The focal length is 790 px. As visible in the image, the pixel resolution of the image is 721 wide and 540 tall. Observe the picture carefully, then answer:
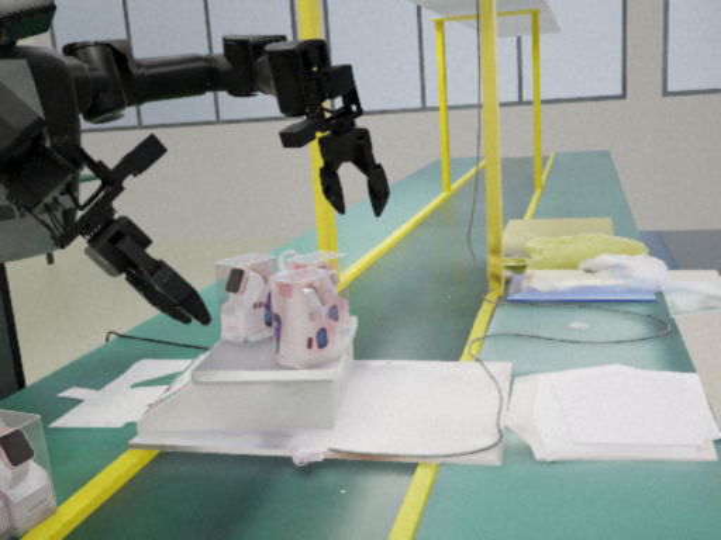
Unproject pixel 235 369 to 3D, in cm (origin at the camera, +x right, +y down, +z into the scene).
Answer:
(-18.5, 14.8, 116.8)

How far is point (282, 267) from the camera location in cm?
217.4

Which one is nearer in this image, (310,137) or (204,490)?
(204,490)

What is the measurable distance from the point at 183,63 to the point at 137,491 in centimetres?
85.2

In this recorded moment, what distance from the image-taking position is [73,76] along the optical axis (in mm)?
1379

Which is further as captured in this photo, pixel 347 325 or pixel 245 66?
pixel 245 66

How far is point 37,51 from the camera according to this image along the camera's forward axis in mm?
1290

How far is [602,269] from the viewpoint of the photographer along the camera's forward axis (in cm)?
189.8

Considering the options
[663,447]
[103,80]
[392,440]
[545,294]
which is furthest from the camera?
[545,294]

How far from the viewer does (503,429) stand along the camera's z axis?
3.709ft

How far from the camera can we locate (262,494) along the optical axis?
3.432 feet

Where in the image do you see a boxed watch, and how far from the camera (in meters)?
[316, 318], 1.157 meters

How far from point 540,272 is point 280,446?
104.7 centimetres

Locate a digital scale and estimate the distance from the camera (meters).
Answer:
[262,400], 1.167 meters

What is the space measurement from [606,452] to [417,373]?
419 millimetres

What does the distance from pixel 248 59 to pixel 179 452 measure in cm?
81.0

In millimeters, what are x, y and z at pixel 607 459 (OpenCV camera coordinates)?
(325, 249, 1032)

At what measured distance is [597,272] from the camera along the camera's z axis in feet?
6.24

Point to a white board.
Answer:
(366,422)

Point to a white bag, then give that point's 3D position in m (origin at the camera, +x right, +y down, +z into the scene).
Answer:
(604, 265), at (0.595, -0.012, 1.913)

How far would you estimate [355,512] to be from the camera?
0.98 m
